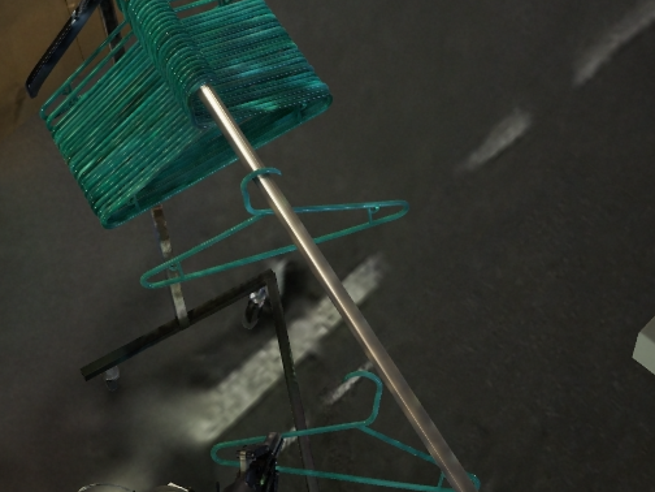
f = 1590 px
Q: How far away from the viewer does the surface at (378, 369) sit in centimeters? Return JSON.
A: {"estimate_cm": 207}
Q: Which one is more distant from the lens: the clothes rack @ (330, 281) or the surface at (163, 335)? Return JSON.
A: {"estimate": "surface at (163, 335)"}
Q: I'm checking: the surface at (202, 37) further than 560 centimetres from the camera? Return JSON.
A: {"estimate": false}
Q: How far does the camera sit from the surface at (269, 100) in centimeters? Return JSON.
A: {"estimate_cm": 246}
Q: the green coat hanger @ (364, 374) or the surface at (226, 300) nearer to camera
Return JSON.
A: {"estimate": "green coat hanger @ (364, 374)"}
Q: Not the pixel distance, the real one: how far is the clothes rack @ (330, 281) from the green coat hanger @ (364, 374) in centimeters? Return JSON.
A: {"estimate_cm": 23}
